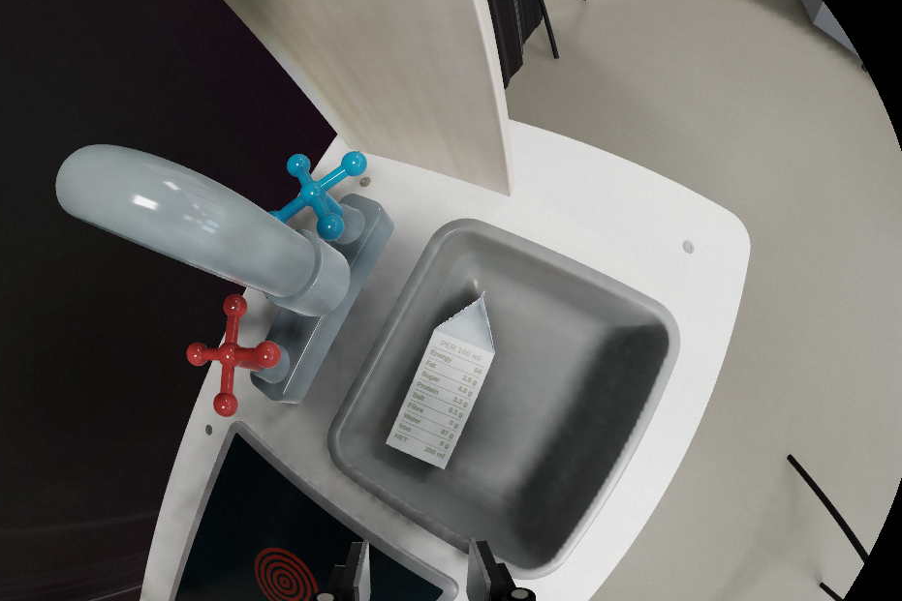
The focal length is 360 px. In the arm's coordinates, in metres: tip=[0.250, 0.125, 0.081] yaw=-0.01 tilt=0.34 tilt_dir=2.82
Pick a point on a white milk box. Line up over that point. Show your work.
White milk box: pixel (464, 359)
Spot straight below the gripper: (431, 546)
Error right in the image ≈ 0.014 m
Error up in the image ≈ 0.105 m
Image right, in the arm's axes = (cos(yaw), sin(yaw)) = (cos(-0.01), sin(-0.01)) = (1.000, -0.010)
Image up, in the arm's axes = (-sin(yaw), cos(yaw)) = (0.010, 1.000)
Move = error right * image right + error up * image up = 0.014 * (1.000, -0.010) + 0.105 * (0.010, 1.000) = (0.015, 0.105) m
Target = tip + move = (0.250, 0.125) + (0.015, 0.105) = (0.265, 0.230) m
Length of the move = sqrt(0.015^2 + 0.105^2) = 0.106 m
Lined up before the move (within 0.02 m)? 0.106 >= 0.02, so no
